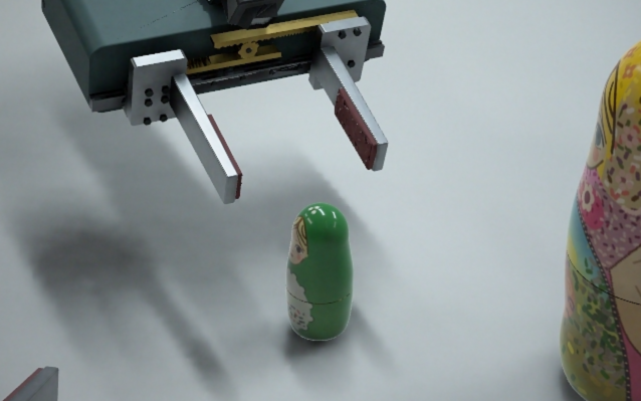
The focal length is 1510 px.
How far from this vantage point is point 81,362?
2.256ft

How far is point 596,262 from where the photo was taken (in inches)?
24.44

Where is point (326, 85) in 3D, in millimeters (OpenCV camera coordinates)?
(3, -55, 727)

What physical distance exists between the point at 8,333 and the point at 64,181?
5.19 inches

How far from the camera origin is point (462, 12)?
39.15 inches

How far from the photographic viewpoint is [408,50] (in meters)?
0.948

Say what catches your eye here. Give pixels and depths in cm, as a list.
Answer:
- green doll (315,240): 67.1 cm

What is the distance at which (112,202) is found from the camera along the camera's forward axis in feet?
2.619

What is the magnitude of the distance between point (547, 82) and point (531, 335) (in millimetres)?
250

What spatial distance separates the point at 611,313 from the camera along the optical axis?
0.626 m

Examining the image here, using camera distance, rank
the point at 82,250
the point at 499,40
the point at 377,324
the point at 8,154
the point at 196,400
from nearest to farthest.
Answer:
1. the point at 196,400
2. the point at 377,324
3. the point at 82,250
4. the point at 8,154
5. the point at 499,40

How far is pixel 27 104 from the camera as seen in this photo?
2.901 feet

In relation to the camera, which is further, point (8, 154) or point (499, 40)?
point (499, 40)

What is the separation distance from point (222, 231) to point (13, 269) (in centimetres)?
10.7

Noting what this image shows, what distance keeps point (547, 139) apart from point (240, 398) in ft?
0.922

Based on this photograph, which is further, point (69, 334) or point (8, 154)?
point (8, 154)

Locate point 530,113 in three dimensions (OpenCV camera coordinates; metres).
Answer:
(0.124, -0.051, 0.884)

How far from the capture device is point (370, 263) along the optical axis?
0.755 metres
